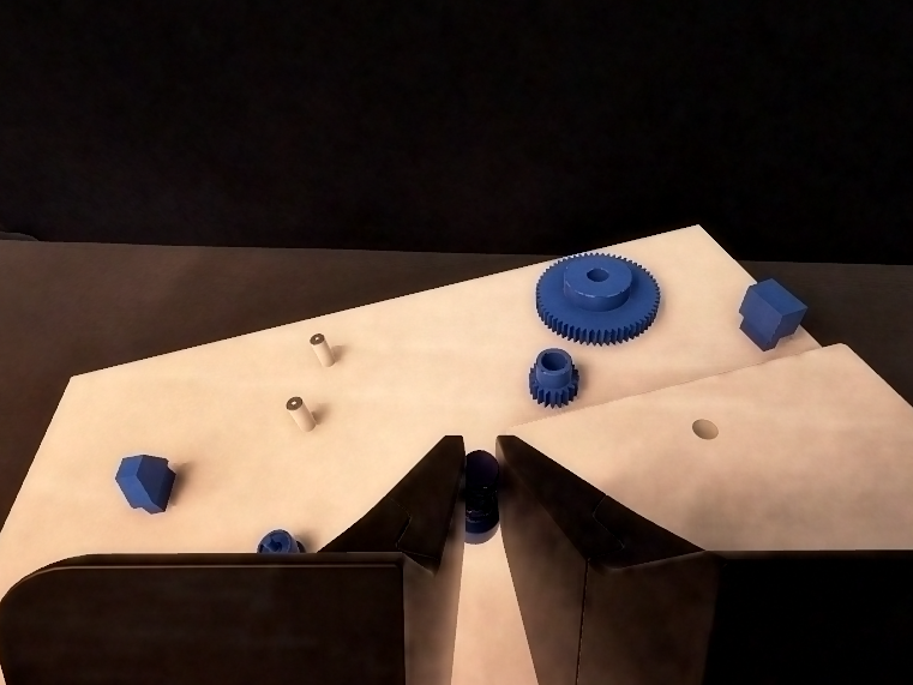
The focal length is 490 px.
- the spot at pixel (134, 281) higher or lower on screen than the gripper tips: Higher
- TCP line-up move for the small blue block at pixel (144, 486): Left by 0.131 metres, then down by 0.060 metres
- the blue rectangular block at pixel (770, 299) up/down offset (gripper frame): Up by 0.014 metres
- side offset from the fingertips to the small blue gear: Right by 0.039 metres
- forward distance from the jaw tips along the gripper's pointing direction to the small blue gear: 0.105 metres
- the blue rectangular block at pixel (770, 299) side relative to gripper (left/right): Right
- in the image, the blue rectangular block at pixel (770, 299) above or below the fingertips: Above
